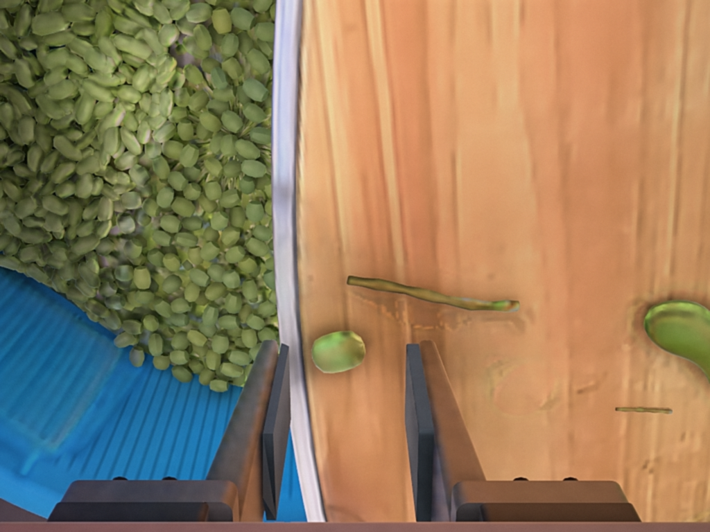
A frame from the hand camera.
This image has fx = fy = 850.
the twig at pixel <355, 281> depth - 8 in
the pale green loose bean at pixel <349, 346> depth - 8 in
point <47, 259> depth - 20 in
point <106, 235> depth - 20 in
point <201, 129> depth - 19 in
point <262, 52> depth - 18 in
